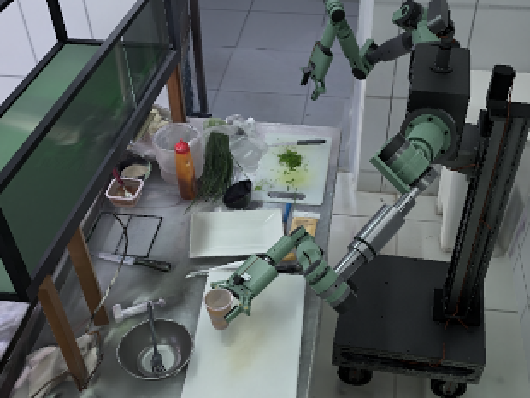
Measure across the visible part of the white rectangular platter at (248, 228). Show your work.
Real size ≈ 30.0 cm
Edges: (189, 235), (283, 230)
Size in pixels = sqrt((283 - 189)^2 + (235 - 230)^2) = 94 px
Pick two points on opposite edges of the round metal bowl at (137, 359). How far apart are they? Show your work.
Real size ≈ 19.0 cm
Edges: (131, 373), (181, 323)
Size in pixels = sqrt((181 - 131)^2 + (373 - 323)^2) = 71 px
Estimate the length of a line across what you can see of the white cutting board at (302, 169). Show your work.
Real size ≈ 24.8 cm
Edges: (258, 165), (326, 172)
Size in pixels = sqrt((326 - 258)^2 + (172 - 165)^2) = 68 px
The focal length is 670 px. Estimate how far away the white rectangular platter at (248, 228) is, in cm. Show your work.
Distance = focal length * real size / size in pixels = 670 * 30.0 / 94 = 213.8 cm
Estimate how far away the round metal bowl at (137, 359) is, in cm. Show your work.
Distance = focal length * real size / size in pixels = 670 * 19.0 / 71 = 179.3 cm
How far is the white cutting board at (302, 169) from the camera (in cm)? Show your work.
Distance = focal length * real size / size in pixels = 670 * 24.8 / 68 = 244.4 cm
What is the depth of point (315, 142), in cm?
249.9
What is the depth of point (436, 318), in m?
2.632
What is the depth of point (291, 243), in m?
1.883
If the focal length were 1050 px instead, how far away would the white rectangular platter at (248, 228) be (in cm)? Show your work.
Distance = focal length * real size / size in pixels = 1050 * 30.0 / 94 = 335.1 cm
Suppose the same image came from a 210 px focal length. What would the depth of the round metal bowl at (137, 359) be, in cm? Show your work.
Distance = focal length * real size / size in pixels = 210 * 19.0 / 71 = 56.2 cm
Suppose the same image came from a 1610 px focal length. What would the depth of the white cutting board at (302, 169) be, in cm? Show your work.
Distance = focal length * real size / size in pixels = 1610 * 24.8 / 68 = 587.2 cm
